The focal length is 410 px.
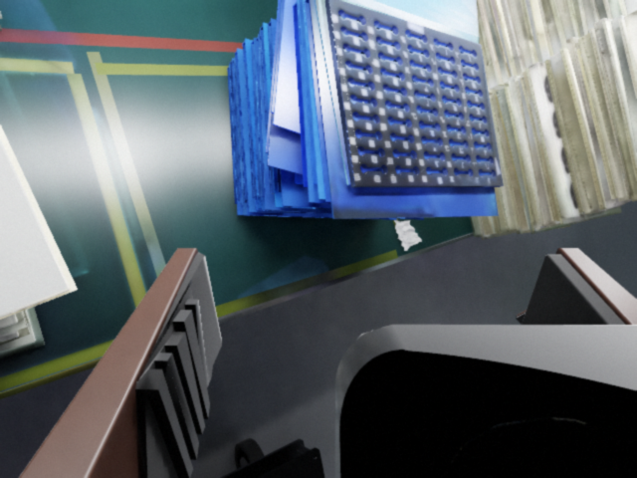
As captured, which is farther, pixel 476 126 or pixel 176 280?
pixel 476 126

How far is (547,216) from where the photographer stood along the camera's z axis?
88.7 cm

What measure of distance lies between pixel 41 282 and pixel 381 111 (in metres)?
0.423

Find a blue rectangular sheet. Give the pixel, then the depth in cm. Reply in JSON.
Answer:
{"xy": [381, 204], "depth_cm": 52.6}

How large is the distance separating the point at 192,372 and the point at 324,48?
50.5 cm

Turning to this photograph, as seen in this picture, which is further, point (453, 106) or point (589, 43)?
point (589, 43)

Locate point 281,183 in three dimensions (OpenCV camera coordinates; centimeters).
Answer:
(-5.1, -7.5, 55.6)

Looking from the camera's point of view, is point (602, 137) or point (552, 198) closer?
point (602, 137)

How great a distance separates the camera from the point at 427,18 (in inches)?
24.39

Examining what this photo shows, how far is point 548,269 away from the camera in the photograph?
0.087m

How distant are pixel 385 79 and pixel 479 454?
1.886ft

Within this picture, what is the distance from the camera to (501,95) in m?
0.936

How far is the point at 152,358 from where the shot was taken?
0.063 m

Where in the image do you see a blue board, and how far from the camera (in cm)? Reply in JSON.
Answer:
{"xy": [394, 59], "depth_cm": 56.3}

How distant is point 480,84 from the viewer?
0.665 m

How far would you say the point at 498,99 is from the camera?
943 millimetres

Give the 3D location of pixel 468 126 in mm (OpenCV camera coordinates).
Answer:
(232, -173, 632)

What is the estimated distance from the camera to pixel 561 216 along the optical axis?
2.796 ft

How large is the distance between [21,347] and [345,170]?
0.465m
